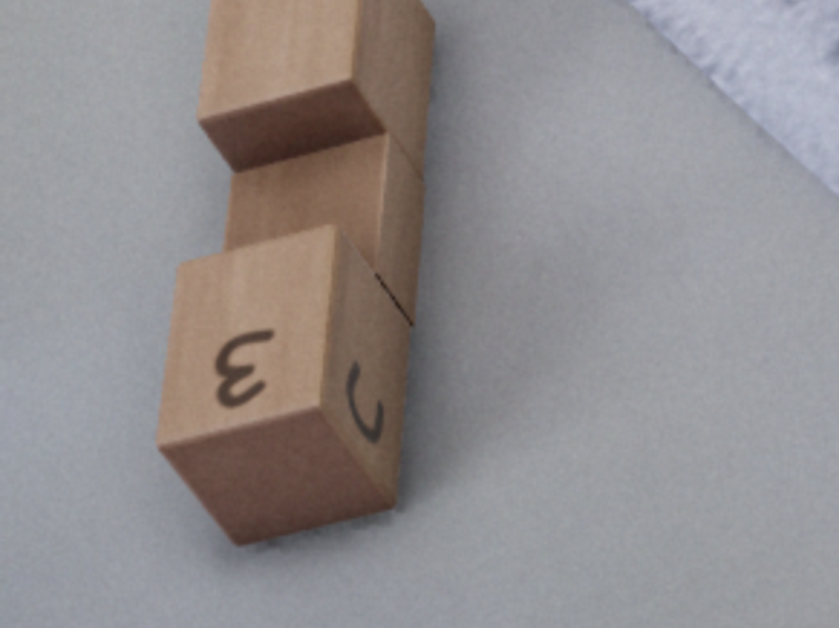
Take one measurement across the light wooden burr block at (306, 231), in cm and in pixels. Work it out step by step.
Physical size ~ 2.0 cm
Edge pixels: (225, 224), (420, 243)
Size in pixels = sqrt((420 - 225)**2 + (243 - 224)**2) = 196 px
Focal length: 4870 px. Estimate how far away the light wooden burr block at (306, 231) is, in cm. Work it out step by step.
Distance = focal length * physical size / size in pixels = 4870 * 2.0 / 196 = 49.7 cm
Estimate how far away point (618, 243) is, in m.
0.498
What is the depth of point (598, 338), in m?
0.490
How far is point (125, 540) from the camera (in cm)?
49.6
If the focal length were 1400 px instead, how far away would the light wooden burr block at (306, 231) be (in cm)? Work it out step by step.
Distance = focal length * physical size / size in pixels = 1400 * 2.0 / 196 = 14.3 cm
